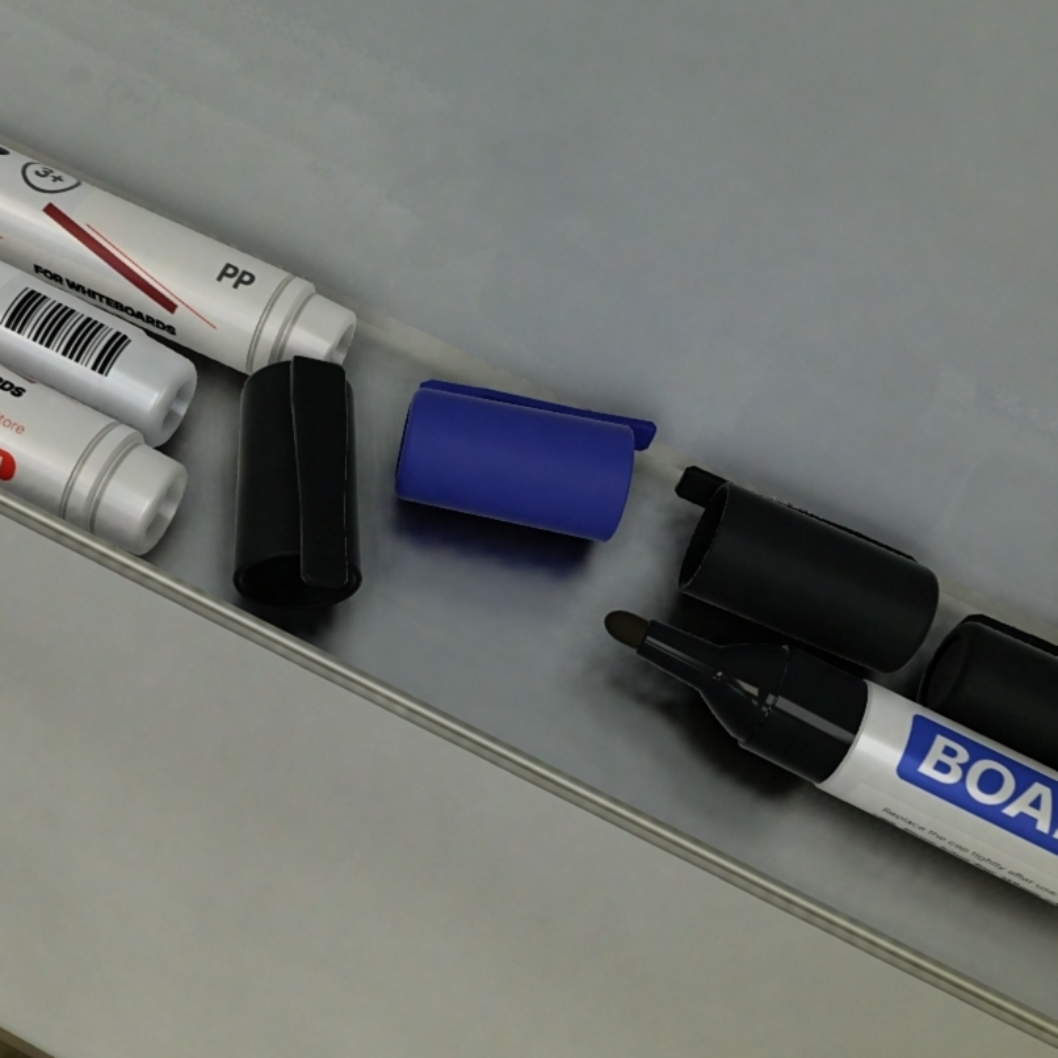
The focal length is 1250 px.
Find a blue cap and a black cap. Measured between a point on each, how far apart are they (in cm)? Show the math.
Blue cap: at (461, 435), depth ≈ 16.5 cm
Black cap: at (306, 570), depth ≈ 14.9 cm
Gap across the image ≈ 2.6 cm
Depth gap = 16.5 − 14.9 = 1.6 cm
Total distance = √(gap across the image² + depth gap²) = √(2.6² + 1.6²) = 3.1 cm
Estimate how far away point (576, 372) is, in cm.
17.9
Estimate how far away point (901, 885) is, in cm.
15.9
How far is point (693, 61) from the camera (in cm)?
13.9
